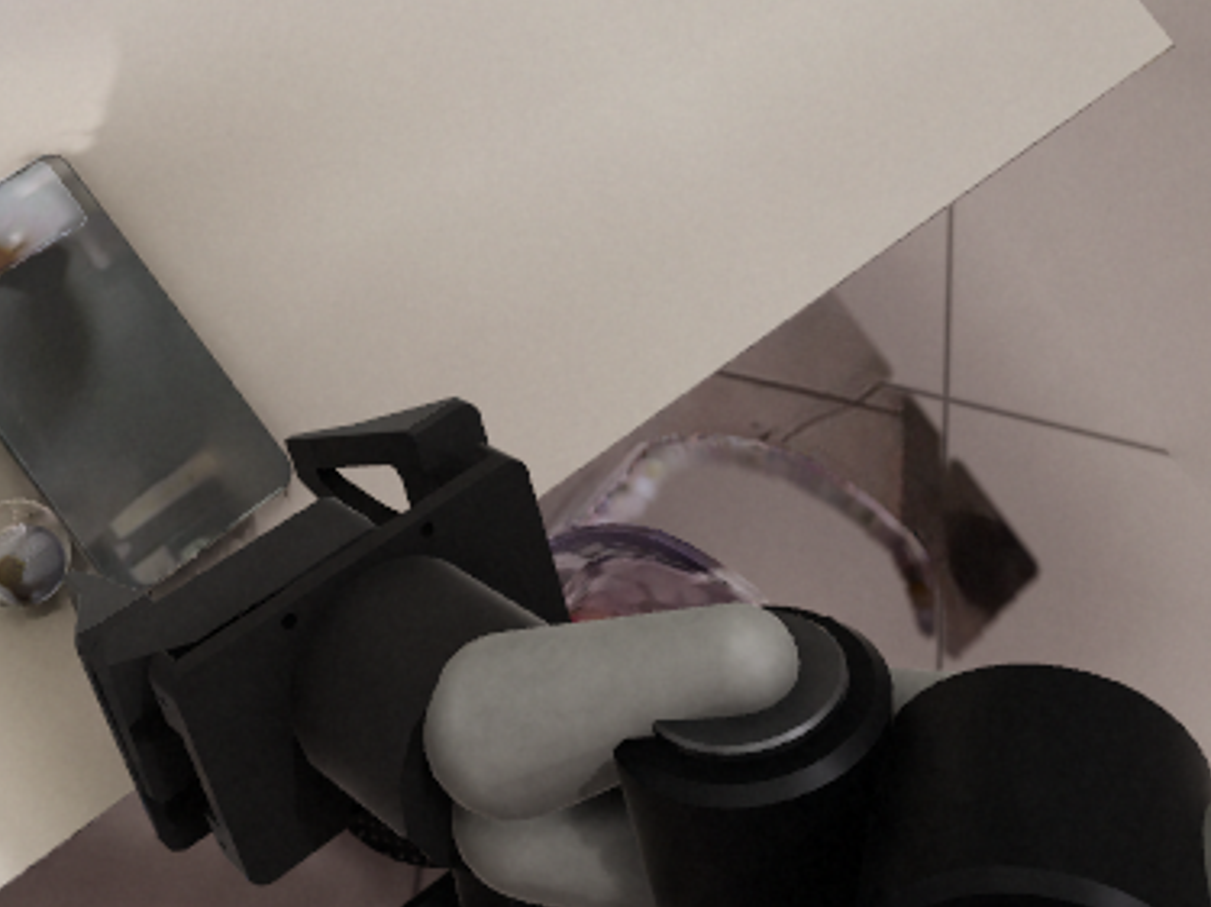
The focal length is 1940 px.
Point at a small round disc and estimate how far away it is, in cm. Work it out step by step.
Location: (27, 556)
Edges: (16, 500), (16, 609)
Span in the image = 609 − 500 = 109 px
Real span ≈ 3.6 cm
Depth = focal length × real span / span in the image = 1940 × 3.6 / 109 = 64.1 cm
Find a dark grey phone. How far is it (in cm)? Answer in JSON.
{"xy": [175, 447], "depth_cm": 64.5}
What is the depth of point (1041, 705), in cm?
35.5
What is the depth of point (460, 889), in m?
0.475
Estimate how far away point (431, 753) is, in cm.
40.7
